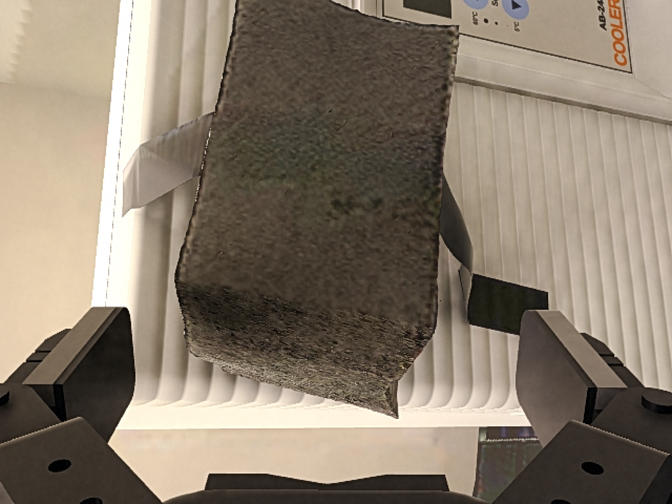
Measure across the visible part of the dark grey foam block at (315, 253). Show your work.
True size ≈ 10.5 cm
Opposite edges: (285, 388), (369, 15)
Size in pixels = √((369 - 285)² + (388 - 15)²) = 382 px
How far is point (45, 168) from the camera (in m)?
1.06
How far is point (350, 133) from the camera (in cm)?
16.7
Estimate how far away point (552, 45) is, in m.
0.29
